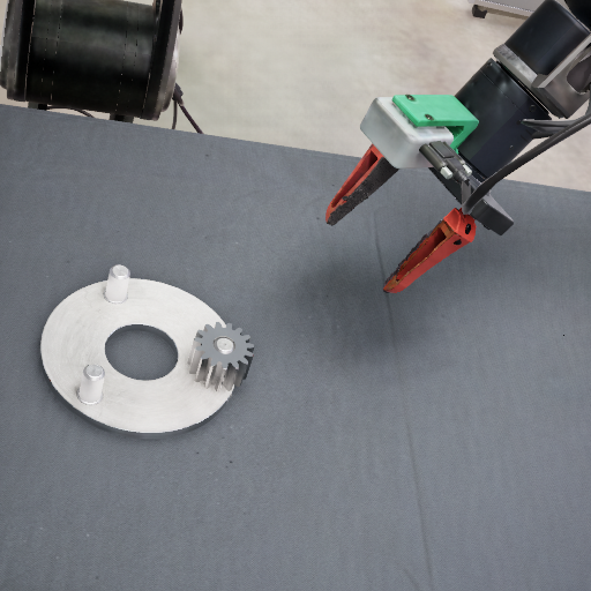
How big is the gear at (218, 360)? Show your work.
Physical size ≈ 4.5 cm
Opposite edges: (211, 385), (231, 323)
Size in pixels = sqrt((231 - 211)^2 + (385 - 323)^2) = 65 px
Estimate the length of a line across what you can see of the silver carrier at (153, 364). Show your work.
Physical size ≈ 13.7 cm
Opposite edges: (47, 320), (230, 396)
Size in pixels = sqrt((230 - 47)^2 + (396 - 320)^2) = 198 px
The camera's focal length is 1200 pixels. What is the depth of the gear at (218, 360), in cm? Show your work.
Distance = focal length * physical size / size in pixels = 1200 * 4.5 / 65 = 83.1 cm
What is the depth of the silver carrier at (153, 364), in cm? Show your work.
Distance = focal length * physical size / size in pixels = 1200 * 13.7 / 198 = 83.0 cm
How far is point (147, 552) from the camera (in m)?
0.74
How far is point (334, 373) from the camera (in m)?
0.87
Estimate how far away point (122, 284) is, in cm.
84.4
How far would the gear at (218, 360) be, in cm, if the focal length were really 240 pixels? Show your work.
Distance = focal length * physical size / size in pixels = 240 * 4.5 / 65 = 16.6 cm
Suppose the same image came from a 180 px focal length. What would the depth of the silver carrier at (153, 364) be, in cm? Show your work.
Distance = focal length * physical size / size in pixels = 180 * 13.7 / 198 = 12.5 cm
